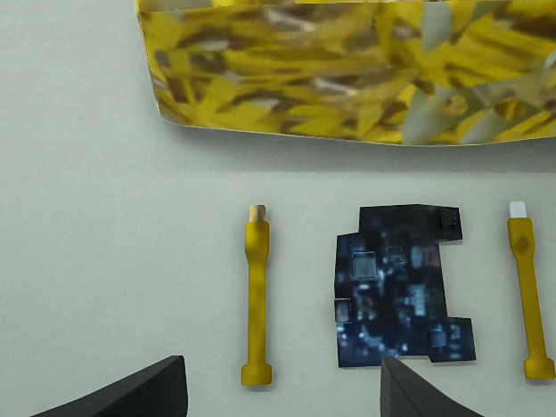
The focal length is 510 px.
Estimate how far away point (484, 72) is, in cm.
17.6
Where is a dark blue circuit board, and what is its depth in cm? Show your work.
Position in the image: (402, 299)
Edge pixels: (397, 204), (406, 355)
Size in the image = sqrt((406 - 397)^2 + (355 - 204)^2) = 151 px
Actual size: about 5.8 cm
Distance = focal length * actual size / size in the image = 510 * 5.8 / 151 = 19.6 cm
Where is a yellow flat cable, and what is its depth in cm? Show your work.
Position in the image: (527, 281)
Edge pixels: (518, 201), (540, 378)
Size in the image = sqrt((540 - 518)^2 + (378 - 201)^2) = 178 px
Actual size: about 6.7 cm
Distance = focal length * actual size / size in the image = 510 * 6.7 / 178 = 19.2 cm
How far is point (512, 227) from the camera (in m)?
0.198
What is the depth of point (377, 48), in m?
0.167
